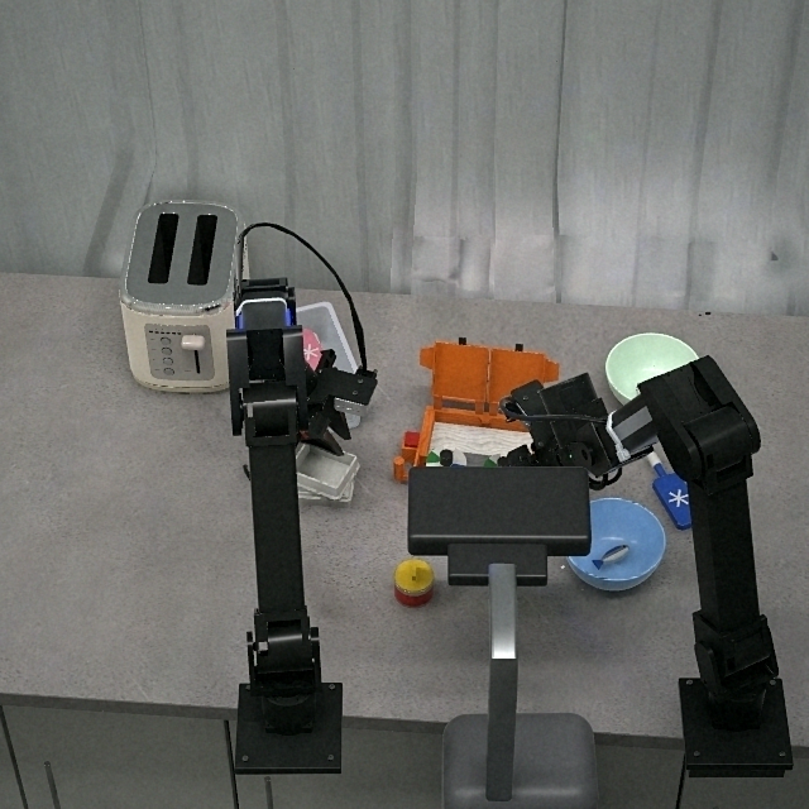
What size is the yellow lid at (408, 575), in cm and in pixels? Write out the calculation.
Physical size ≈ 4.9 cm
Endpoints: (394, 575), (433, 575)
Size in the image = 433 - 394 = 39 px
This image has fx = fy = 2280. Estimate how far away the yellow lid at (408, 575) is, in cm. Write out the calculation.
Depth = focal length × physical size / size in the image = 2280 × 4.9 / 39 = 286.5 cm
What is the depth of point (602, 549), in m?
2.908
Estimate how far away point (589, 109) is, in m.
2.944
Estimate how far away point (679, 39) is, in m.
2.840
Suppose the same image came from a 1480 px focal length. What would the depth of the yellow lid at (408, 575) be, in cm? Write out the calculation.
Depth = focal length × physical size / size in the image = 1480 × 4.9 / 39 = 185.9 cm
